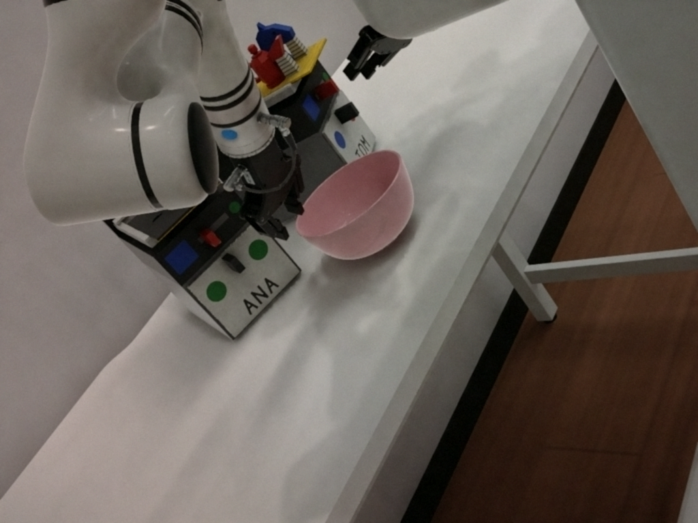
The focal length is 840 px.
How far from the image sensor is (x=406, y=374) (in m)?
0.791

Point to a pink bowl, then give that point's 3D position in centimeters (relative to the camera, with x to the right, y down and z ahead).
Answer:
(366, 225), at (1.9, -3.9, 92.2)

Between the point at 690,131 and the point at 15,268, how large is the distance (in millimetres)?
889

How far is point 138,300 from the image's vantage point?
127.4 cm

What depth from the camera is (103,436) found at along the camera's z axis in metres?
1.062

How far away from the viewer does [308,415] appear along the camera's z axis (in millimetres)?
832

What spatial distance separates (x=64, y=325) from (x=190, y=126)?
787 mm

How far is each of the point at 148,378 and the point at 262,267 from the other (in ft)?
0.747

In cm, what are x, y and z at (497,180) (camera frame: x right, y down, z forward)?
(16.8, -9.1, 94.8)

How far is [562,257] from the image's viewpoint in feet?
6.666

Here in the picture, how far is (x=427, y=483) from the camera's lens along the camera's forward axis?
5.469 feet

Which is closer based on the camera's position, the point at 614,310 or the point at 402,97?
the point at 402,97

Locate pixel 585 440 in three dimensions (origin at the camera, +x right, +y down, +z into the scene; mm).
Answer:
(446, 337, 1584)

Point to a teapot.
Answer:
(270, 76)

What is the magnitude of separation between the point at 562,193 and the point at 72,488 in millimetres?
1471

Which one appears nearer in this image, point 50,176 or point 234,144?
point 50,176

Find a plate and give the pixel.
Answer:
(313, 56)

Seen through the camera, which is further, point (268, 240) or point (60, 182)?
point (268, 240)

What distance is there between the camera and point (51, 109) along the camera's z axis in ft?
1.588

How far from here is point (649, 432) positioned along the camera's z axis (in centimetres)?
151.1
